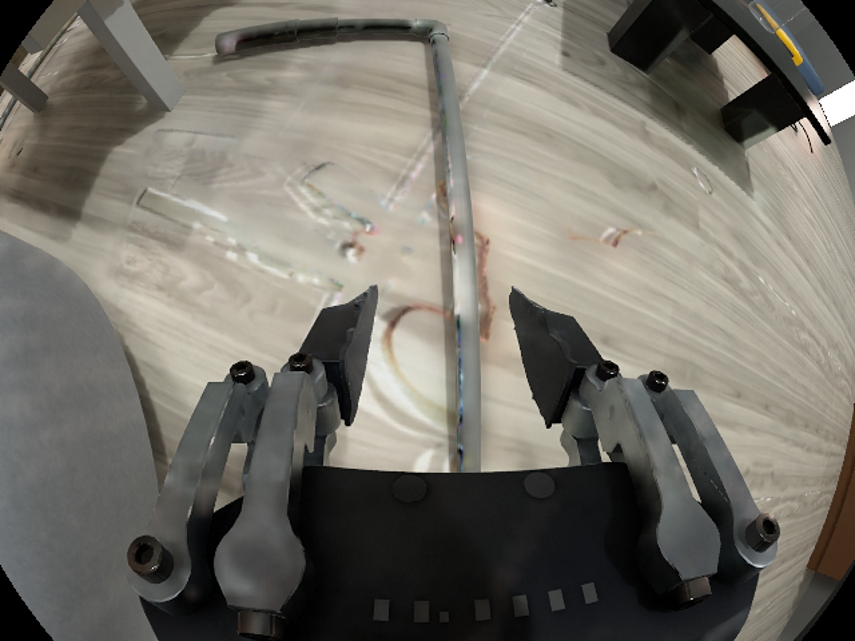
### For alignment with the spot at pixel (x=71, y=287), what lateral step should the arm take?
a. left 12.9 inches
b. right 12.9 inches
a. left 12.9 inches

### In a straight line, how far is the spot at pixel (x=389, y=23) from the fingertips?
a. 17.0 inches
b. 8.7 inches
a. 17.0 inches

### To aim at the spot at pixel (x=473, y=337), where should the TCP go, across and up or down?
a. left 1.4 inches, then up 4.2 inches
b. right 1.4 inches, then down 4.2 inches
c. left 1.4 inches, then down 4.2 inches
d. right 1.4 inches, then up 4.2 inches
b. right 1.4 inches, then down 4.2 inches

